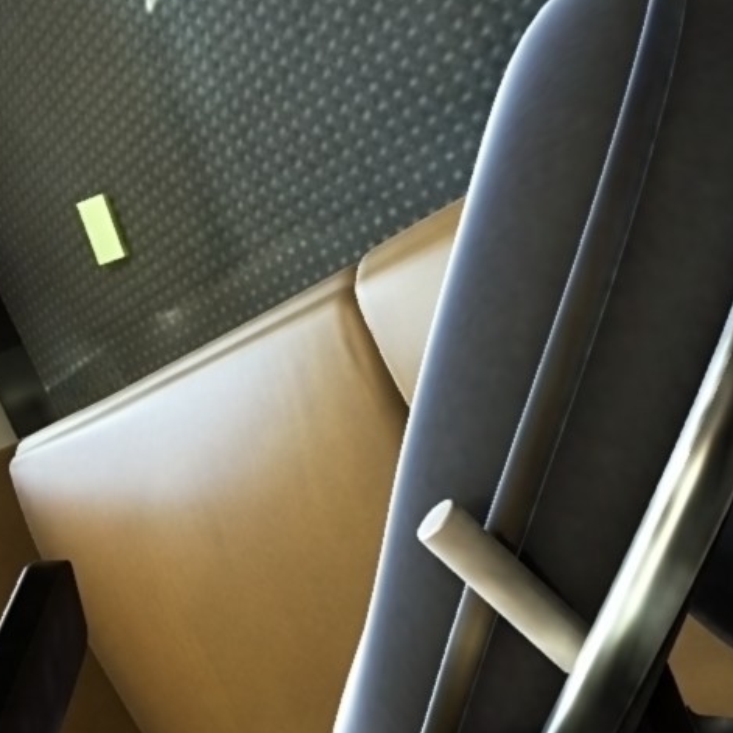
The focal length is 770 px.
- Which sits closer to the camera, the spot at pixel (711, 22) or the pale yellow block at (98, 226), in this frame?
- The spot at pixel (711, 22)
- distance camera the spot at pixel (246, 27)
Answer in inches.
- Approximately 41.0 inches
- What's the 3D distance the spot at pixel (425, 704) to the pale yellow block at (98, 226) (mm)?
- Approximately 1372 millimeters
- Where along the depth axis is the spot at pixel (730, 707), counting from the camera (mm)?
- Approximately 420 millimeters
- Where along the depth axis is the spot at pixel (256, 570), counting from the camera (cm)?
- Approximately 60.8 centimeters
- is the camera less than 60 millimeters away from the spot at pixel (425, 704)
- No
